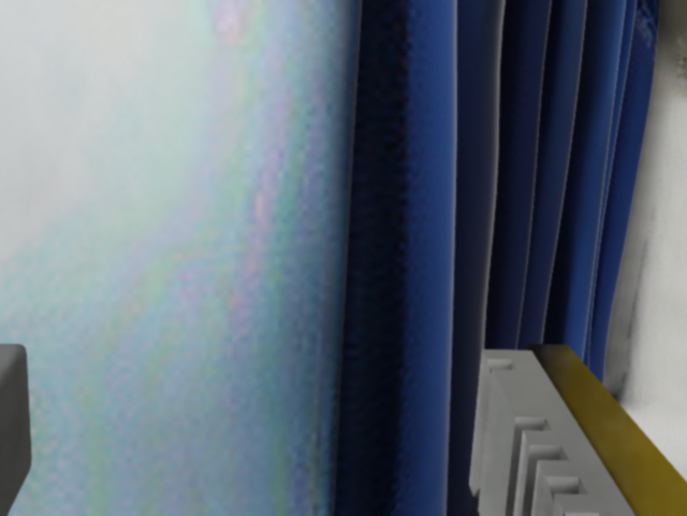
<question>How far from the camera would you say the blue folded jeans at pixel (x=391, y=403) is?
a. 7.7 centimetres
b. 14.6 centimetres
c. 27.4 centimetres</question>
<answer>b</answer>
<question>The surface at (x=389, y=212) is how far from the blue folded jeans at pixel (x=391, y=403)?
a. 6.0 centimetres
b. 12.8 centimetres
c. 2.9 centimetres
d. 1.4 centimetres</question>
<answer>c</answer>
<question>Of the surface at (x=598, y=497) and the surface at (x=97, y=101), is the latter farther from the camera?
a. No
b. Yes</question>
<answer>b</answer>
